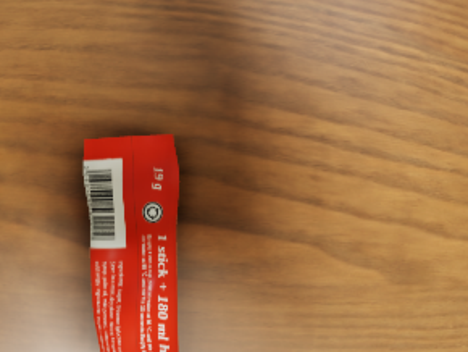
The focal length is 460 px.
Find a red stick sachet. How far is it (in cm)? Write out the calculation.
Pixel: (125, 275)
Edge pixels: (97, 336), (177, 335)
Apparent span = √((177 - 97)² + (336 - 335)²) = 80 px
True span ≈ 2.8 cm
Depth = focal length × true span / apparent span = 460 × 2.8 / 80 = 16.1 cm
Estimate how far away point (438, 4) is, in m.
0.170
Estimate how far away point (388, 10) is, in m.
0.169
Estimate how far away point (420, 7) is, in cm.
17.0
